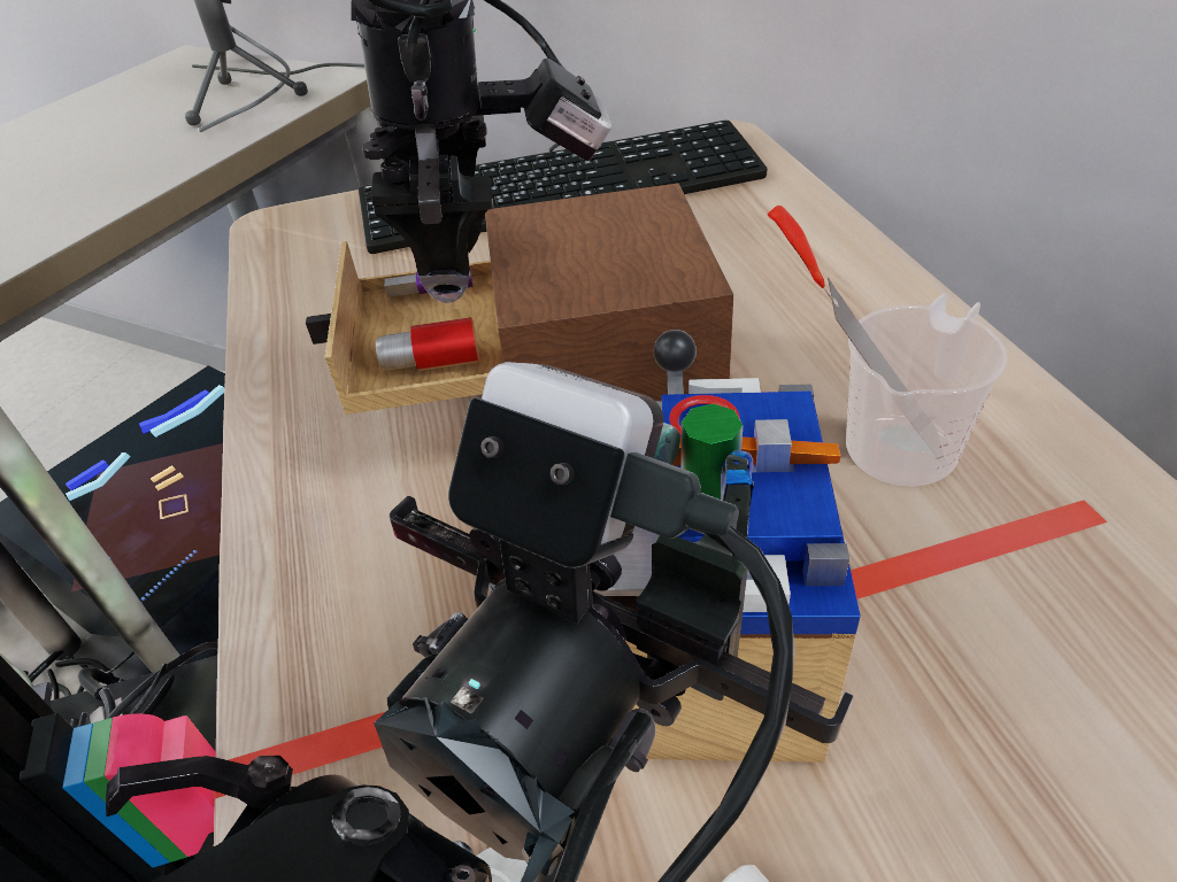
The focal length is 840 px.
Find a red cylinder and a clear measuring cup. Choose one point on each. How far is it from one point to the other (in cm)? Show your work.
Red cylinder: pixel (448, 335), depth ≈ 54.1 cm
Clear measuring cup: pixel (924, 361), depth ≈ 56.7 cm
Gap across the image ≈ 31.6 cm
Depth gap = 56.7 - 54.1 = 2.6 cm
Straight-line distance = sqrt(gap across the image^2 + depth gap^2) = sqrt(31.6^2 + 2.6^2) = 31.7 cm
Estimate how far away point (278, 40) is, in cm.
126.8
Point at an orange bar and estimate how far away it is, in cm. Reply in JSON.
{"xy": [807, 450], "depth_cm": 36.9}
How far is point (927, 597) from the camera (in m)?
0.491
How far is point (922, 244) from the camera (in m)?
1.029
